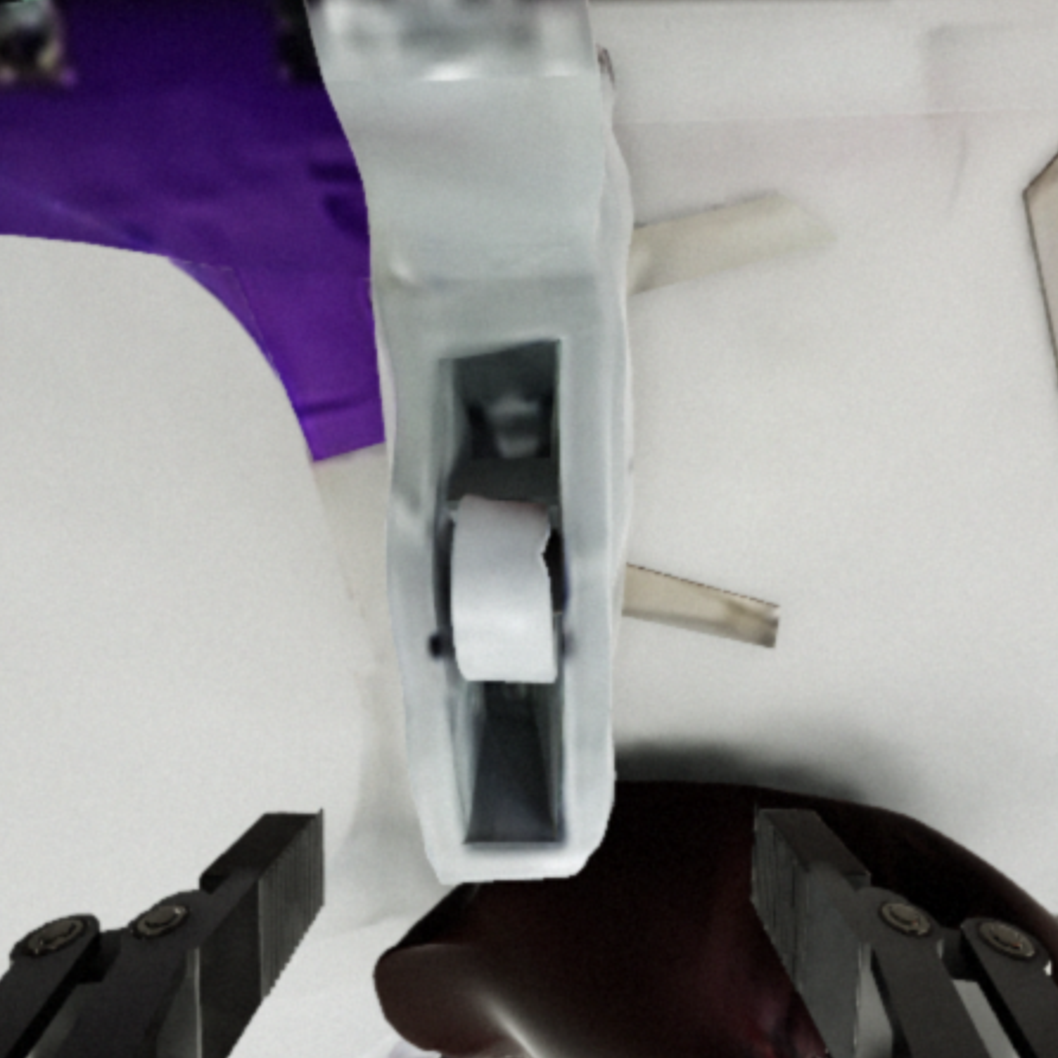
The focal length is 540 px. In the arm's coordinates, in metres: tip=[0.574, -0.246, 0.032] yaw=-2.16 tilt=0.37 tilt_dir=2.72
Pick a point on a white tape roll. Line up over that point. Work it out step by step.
White tape roll: at (513, 644)
Going straight down, the gripper lands at: (534, 682)
Gap right in the image: about -0.004 m
Gap up in the image: about 0.014 m
Image right, in the arm's axes = (cos(yaw), sin(yaw)) = (cos(-2.16), sin(-2.16)) = (-0.556, -0.831)
Image up, in the arm's axes = (-sin(yaw), cos(yaw)) = (0.831, -0.556)
Move = gap right * image right + gap up * image up = -0.004 * (-0.556, -0.831) + 0.014 * (0.831, -0.556) = (0.014, -0.004) m
New position = tip + move = (0.574, -0.246) + (0.014, -0.004) = (0.588, -0.250) m
Length of the move = sqrt(0.014^2 + (-0.004)^2) = 0.015 m
Lined up already (within 0.02 m)? 0.015 < 0.02, so yes
